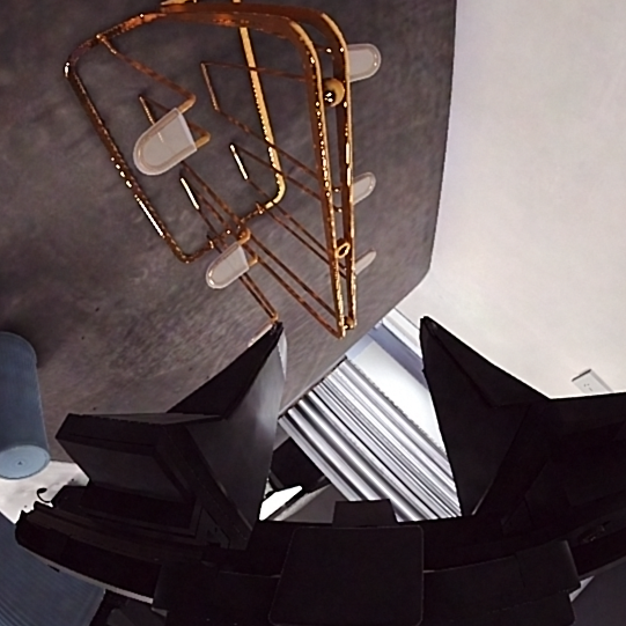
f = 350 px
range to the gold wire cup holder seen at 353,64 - 131 mm.
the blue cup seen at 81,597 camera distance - 113 mm.
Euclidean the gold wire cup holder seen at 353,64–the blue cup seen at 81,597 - 300 mm.
